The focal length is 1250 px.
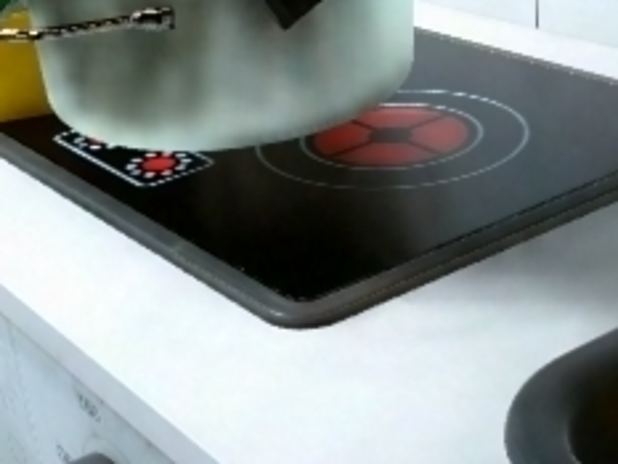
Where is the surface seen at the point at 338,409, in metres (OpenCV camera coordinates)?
(0.007, 0.040, 0.281)

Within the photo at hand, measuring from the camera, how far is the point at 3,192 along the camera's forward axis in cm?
41.4

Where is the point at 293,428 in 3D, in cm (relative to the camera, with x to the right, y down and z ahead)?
(-0.4, 4.4, 27.6)

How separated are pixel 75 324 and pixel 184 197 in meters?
0.074

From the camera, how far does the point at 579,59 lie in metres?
0.491

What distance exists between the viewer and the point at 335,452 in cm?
26.7

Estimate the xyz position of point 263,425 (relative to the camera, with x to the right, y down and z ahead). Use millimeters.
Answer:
(-10, 43, 278)

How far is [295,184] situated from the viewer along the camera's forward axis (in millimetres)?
390

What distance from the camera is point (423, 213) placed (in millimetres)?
363

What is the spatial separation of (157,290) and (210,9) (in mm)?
80

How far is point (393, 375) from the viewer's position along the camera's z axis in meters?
0.293

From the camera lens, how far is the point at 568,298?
1.052 ft

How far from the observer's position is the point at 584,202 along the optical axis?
0.365 metres

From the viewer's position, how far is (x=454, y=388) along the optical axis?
0.286 metres
